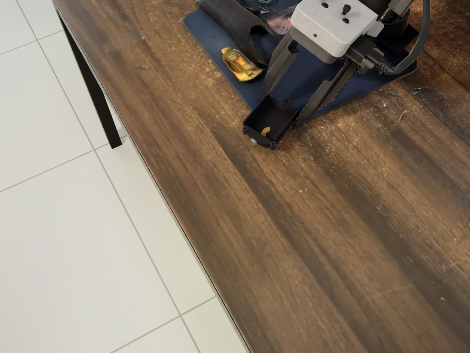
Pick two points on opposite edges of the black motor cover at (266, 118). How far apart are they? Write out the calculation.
Actual size ≈ 3.8 cm
Edges: (253, 109), (286, 133)
Size in the image = √((286 − 253)² + (133 − 109)²) = 41 px
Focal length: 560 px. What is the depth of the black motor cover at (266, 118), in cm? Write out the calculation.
Depth = focal length × actual size / size in the image = 560 × 3.8 / 41 = 51.9 cm
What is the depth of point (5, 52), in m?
1.863
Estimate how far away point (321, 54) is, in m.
0.426
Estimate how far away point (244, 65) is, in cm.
59.6
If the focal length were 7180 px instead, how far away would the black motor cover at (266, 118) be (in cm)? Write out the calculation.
Depth = focal length × actual size / size in the image = 7180 × 3.8 / 41 = 665.5 cm
